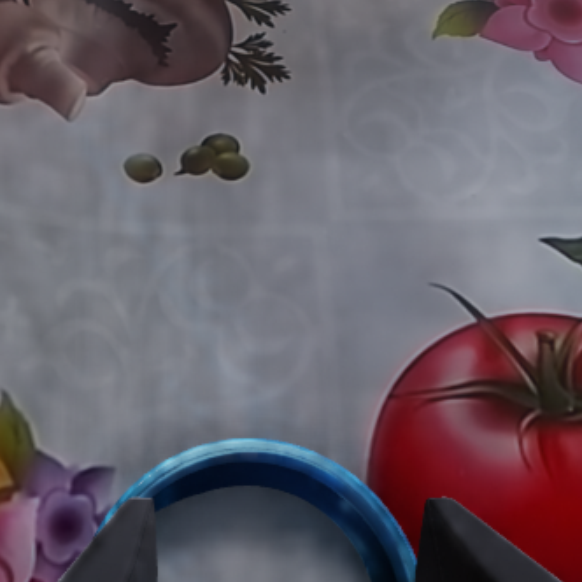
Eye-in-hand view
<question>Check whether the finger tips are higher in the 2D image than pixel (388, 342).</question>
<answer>No.</answer>
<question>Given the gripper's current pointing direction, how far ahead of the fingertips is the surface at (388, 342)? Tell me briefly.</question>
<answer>6.0 centimeters.</answer>
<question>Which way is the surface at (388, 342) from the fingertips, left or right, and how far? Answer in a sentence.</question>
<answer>It's 2.4 centimeters to the right.</answer>
